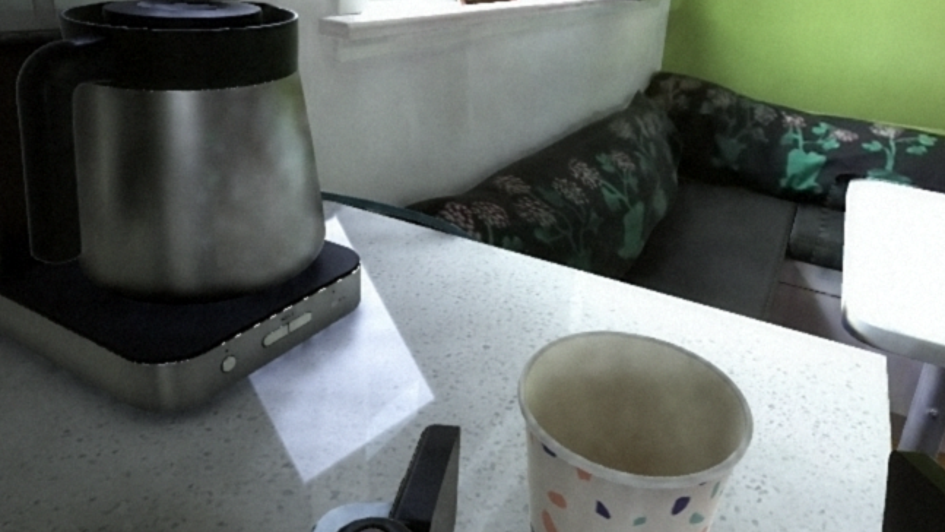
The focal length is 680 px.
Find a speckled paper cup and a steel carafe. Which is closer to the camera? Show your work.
Speckled paper cup: at (603, 402), depth ~ 30.6 cm
Steel carafe: at (162, 152), depth ~ 38.4 cm
Compare the depths: 30.6 < 38.4
Closer to the camera: speckled paper cup
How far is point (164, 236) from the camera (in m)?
0.396
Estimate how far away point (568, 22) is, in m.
1.529
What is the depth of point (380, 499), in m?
0.341
